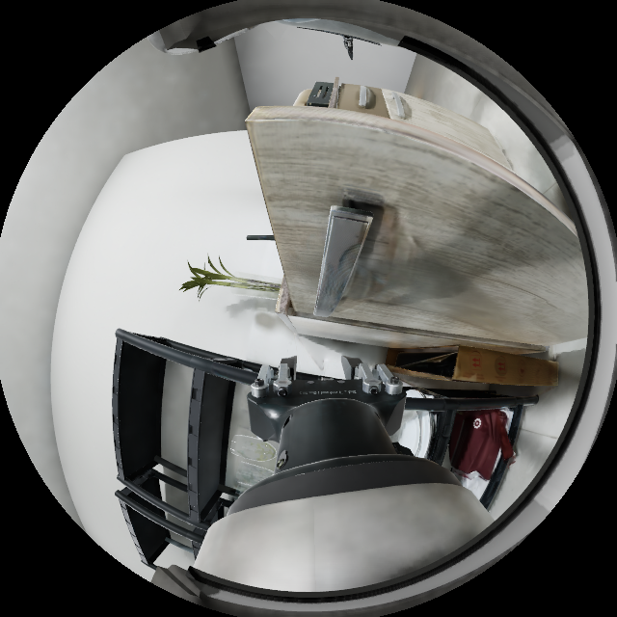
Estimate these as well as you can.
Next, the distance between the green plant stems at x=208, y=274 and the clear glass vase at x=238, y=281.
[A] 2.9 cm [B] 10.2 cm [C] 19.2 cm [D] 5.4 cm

B

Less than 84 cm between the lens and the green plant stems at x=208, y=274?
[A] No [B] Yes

B

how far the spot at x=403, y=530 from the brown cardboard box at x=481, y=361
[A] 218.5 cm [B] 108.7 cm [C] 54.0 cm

C

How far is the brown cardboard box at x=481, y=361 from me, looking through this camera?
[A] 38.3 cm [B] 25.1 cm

A

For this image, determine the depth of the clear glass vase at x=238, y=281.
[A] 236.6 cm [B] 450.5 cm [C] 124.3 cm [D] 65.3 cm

D

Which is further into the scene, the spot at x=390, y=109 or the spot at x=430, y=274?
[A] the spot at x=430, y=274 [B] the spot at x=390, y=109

B

